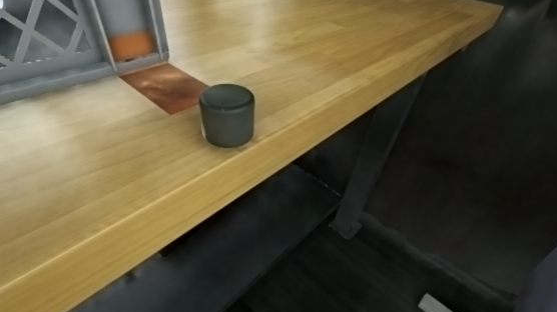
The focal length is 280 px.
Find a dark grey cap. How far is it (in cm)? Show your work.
Pixel: (223, 131)
Opposite edges: (226, 84), (226, 147)
Size in the image = 147 - 84 = 63 px
Actual size ≈ 3.6 cm
Distance = focal length * actual size / size in the image = 280 * 3.6 / 63 = 16.0 cm
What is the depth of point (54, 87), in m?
0.184
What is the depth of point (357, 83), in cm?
23.0
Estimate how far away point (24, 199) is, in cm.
12.2
